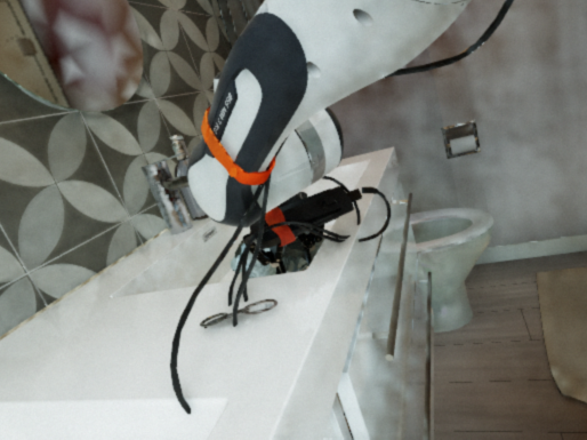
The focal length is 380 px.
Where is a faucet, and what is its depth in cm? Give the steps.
Location: (177, 221)
Opposite edges: (166, 179), (189, 229)
Size in the image = sqrt((189 - 166)**2 + (229 - 179)**2) = 55 px
True size ~ 11.7 cm
Depth = focal length * true size / size in the image = 380 * 11.7 / 55 = 80.8 cm
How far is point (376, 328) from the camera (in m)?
0.525
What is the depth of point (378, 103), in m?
1.870
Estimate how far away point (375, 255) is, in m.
0.602
